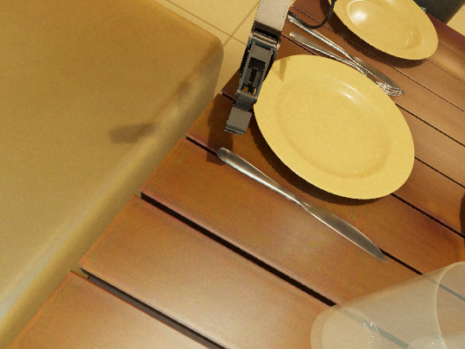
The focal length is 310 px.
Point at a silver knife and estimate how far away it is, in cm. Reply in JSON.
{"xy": [252, 173], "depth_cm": 34.6}
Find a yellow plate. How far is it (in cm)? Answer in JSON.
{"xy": [337, 104], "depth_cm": 44.0}
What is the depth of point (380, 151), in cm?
41.8
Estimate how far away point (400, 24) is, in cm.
59.4
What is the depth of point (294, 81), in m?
0.420
